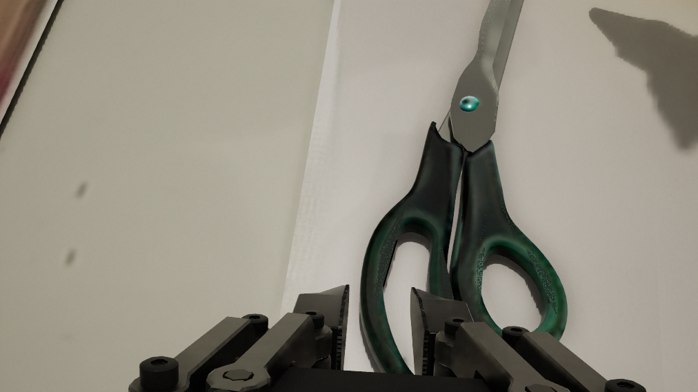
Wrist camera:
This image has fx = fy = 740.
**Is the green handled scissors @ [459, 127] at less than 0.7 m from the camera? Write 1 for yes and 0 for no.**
1

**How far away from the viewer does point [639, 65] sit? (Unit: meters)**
The depth is 0.324 m.

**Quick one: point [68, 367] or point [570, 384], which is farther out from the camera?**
Point [68, 367] is deeper.

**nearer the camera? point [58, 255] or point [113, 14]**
Point [58, 255] is the nearer one.

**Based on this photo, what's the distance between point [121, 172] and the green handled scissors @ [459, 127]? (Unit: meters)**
Looks like 0.140 m.

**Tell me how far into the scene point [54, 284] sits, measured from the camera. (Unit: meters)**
0.282 m.

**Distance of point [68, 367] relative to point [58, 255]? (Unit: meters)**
It's about 0.046 m.

